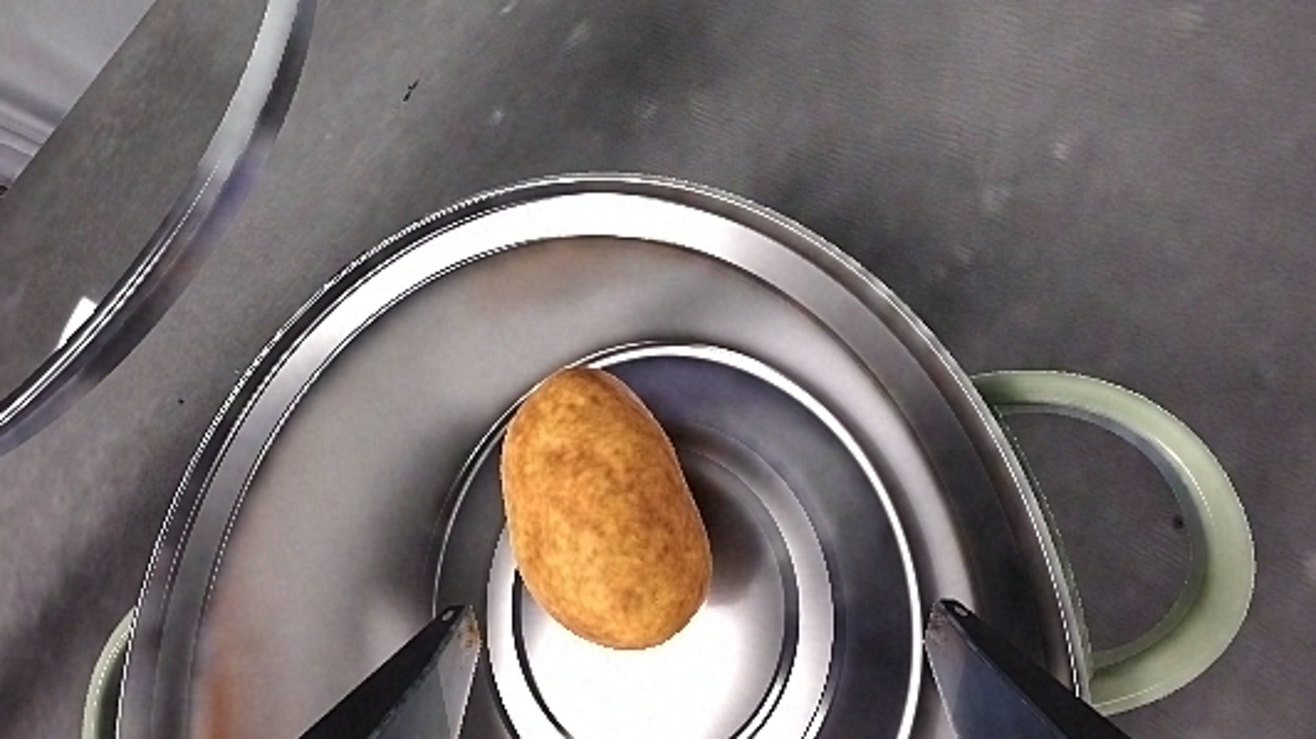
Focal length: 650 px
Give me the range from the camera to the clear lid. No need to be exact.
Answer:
14 centimeters
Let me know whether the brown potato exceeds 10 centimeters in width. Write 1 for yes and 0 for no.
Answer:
0
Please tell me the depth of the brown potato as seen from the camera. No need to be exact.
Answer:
19 centimeters
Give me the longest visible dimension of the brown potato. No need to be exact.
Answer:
9 centimeters
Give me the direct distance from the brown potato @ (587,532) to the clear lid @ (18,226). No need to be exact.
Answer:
15 centimeters
